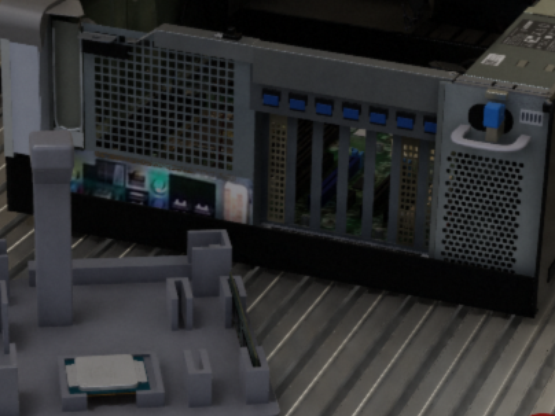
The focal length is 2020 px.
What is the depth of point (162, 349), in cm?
137.6
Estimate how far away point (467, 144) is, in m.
1.392
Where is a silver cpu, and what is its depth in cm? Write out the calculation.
Pixel: (100, 380)
Edges: (67, 377), (146, 372)
Size in pixels = √((146 - 67)² + (377 - 372)²) = 79 px
Real size ≈ 5.1 cm
Distance from the camera = focal length × real size / size in pixels = 2020 × 5.1 / 79 = 130.4 cm
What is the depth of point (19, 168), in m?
1.529
